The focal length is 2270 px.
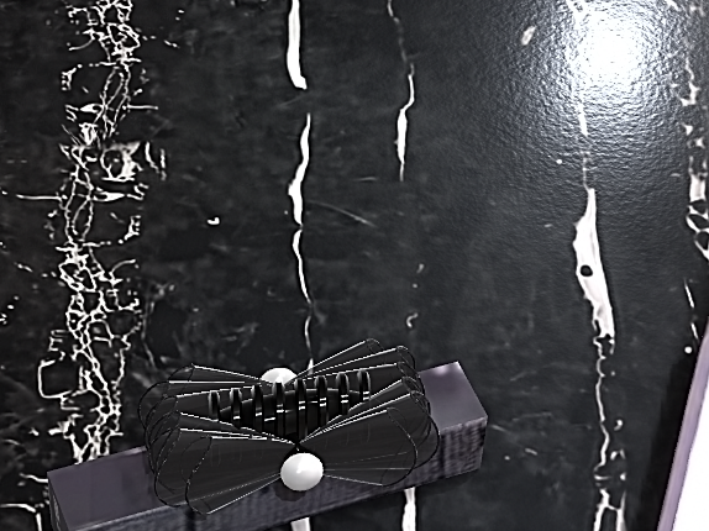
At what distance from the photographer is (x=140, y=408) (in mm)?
572

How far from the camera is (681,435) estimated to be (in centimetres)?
61.9

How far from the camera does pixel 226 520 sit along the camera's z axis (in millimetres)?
584

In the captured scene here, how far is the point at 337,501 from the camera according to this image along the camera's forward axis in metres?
0.596

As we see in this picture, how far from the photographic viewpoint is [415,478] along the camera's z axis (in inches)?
23.71

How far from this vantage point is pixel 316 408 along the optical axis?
56.5cm

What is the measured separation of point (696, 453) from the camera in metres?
0.542

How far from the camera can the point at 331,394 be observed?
22.38 inches

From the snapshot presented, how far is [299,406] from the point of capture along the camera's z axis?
22.07 inches
